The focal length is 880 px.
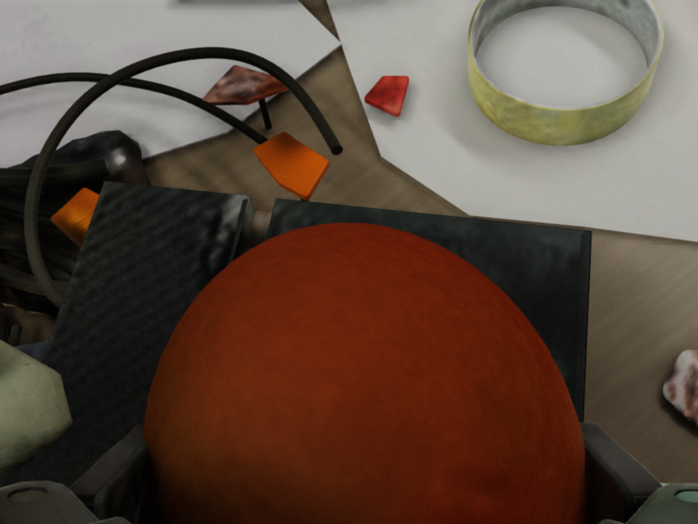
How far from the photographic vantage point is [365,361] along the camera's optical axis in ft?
0.419

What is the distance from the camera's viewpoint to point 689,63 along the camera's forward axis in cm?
39.5

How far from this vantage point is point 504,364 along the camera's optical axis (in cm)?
13.3

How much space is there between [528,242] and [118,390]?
12.0 cm

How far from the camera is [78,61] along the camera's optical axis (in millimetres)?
417

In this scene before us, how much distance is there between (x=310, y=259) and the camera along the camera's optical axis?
0.144 meters

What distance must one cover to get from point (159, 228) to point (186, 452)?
0.134 metres

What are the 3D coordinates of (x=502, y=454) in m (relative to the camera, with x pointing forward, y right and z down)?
(0.125, 0.022, 0.027)

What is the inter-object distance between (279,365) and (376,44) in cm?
30.7

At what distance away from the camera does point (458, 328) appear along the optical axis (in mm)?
134

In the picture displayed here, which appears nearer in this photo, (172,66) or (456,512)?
(456,512)

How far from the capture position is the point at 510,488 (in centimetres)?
12.4

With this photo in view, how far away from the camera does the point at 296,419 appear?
125mm

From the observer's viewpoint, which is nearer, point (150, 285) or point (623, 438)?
point (150, 285)

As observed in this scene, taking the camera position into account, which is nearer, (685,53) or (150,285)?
(150,285)

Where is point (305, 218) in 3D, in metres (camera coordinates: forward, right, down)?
(0.256, -0.013, -0.013)

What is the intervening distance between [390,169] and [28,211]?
15.0cm

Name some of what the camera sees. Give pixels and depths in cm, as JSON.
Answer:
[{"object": "small red wedge", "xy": [388, 93], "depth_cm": 39.1}, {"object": "yellow tape roll", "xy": [568, 118], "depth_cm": 36.2}, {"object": "small orange slab", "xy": [282, 151], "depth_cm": 32.0}]
